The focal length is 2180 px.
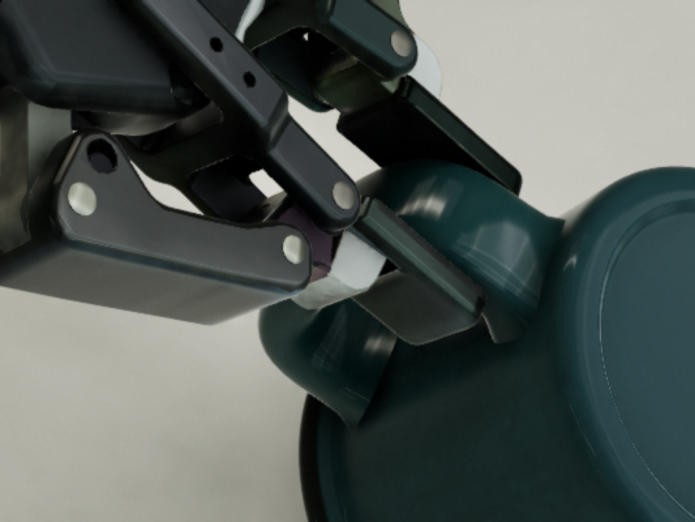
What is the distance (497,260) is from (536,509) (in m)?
0.051

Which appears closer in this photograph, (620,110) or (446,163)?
(446,163)

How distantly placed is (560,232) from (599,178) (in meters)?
0.168

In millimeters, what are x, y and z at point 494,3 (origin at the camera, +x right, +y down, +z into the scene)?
(44, -77, 652)

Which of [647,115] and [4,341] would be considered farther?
[647,115]

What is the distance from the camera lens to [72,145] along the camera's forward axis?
0.374 meters

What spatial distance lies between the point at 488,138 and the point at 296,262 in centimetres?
23.0

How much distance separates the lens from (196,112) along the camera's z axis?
1.370 feet

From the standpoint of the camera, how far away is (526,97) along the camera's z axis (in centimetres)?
63.2

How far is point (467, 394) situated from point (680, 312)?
4.7 cm

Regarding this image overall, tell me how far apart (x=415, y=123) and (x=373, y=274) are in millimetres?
38

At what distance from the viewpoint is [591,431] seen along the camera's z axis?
1.397ft

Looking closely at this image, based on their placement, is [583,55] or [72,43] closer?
[72,43]

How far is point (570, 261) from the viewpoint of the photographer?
0.439m

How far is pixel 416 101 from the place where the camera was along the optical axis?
44.0 cm

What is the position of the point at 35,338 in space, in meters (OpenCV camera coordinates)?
(-0.084, 0.021, 0.584)

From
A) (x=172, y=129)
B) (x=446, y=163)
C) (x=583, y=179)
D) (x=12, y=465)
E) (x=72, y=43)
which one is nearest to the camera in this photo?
(x=72, y=43)

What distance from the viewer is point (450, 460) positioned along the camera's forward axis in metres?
0.459

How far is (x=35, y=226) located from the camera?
0.370m

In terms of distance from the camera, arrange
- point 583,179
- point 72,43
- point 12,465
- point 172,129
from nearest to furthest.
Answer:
point 72,43 → point 172,129 → point 12,465 → point 583,179

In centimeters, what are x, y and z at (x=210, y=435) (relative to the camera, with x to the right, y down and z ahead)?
(-3.6, 4.5, 56.8)

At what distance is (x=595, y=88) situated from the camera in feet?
2.080

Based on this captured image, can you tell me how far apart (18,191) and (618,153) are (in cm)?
27.8
